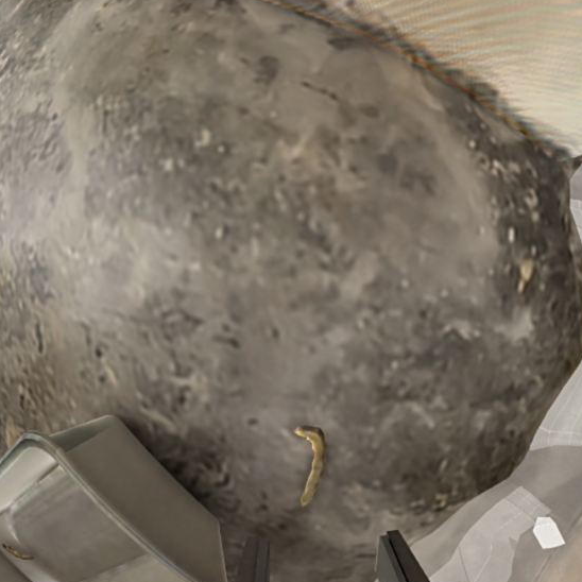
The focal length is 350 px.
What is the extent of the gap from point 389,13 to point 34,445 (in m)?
0.25

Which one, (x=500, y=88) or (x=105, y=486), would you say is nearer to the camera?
(x=105, y=486)

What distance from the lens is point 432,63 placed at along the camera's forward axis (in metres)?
0.16

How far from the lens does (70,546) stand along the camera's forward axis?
186 millimetres

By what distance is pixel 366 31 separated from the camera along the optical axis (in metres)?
0.16

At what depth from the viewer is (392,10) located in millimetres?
131

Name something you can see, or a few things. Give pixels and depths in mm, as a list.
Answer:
- curved yellow-brown scrap (313, 479): 179 mm

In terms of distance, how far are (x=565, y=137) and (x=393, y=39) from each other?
0.363 feet

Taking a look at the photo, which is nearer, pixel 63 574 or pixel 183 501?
pixel 183 501

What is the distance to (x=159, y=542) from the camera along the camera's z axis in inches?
4.67

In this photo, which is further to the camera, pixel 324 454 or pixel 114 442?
pixel 324 454

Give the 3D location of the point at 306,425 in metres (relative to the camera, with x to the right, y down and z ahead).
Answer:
(0.008, 0.071, 0.178)

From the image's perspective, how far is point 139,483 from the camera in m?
0.14

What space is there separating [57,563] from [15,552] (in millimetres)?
49

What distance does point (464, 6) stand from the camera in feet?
0.35

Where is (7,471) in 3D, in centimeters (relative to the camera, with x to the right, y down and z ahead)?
(-13.1, 8.1, 11.0)

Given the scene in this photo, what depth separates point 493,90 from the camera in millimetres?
150

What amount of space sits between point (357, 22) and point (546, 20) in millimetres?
102
